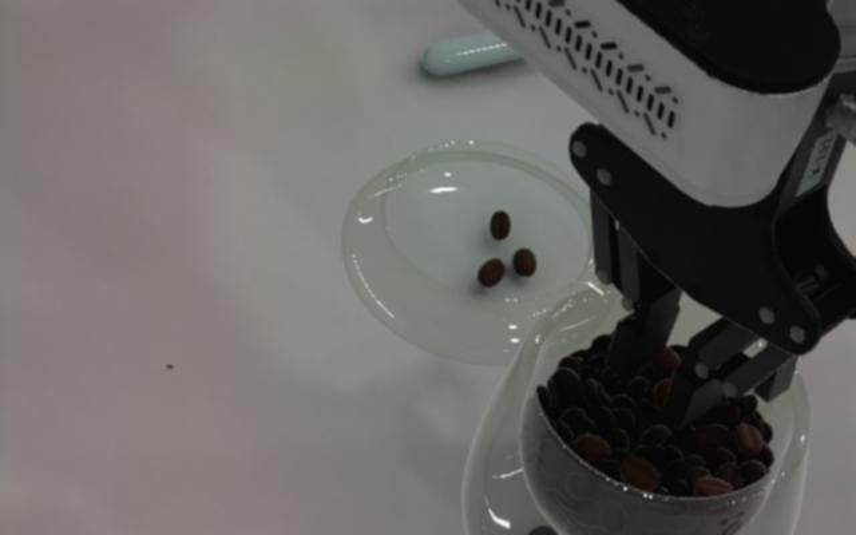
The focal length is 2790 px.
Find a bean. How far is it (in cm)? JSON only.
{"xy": [599, 447], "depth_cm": 78.1}
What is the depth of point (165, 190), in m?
0.912
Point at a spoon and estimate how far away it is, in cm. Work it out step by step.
Pixel: (467, 50)
Edges: (467, 36), (473, 68)
Span in the image = √((473 − 467)² + (68 − 36)²) = 33 px
Physical span ≈ 1.1 cm
Depth = focal length × physical span ÷ span in the image = 2790 × 1.1 ÷ 33 = 93.0 cm
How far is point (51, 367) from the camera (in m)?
0.854
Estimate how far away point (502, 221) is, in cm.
91.5
